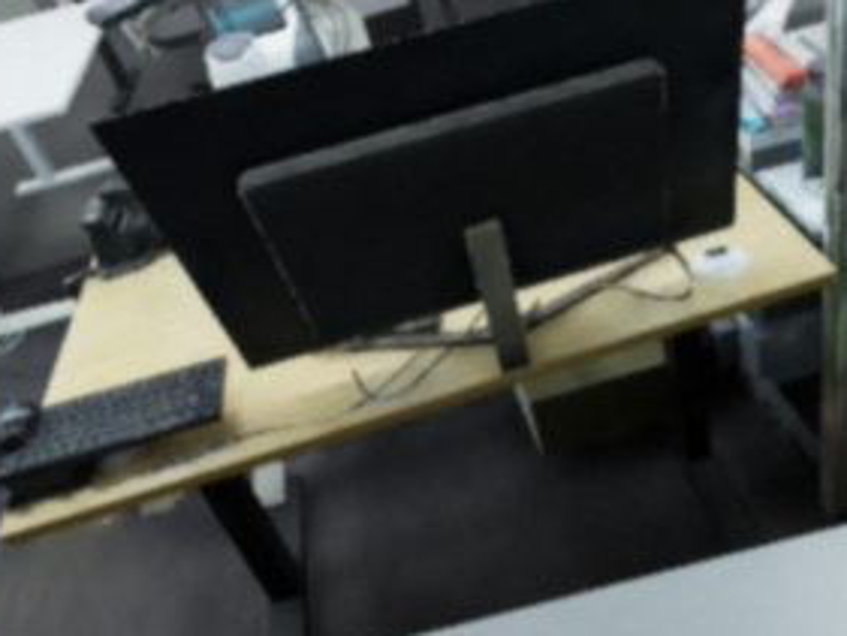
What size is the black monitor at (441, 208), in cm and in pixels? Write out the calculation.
True size ~ 72.1 cm
Endpoints: (190, 277), (737, 128)
Apparent size = sqrt((737 - 190)**2 + (277 - 128)**2) = 567 px
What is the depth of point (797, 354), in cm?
205.0
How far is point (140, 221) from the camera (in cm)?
161.4
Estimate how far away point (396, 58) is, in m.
0.906
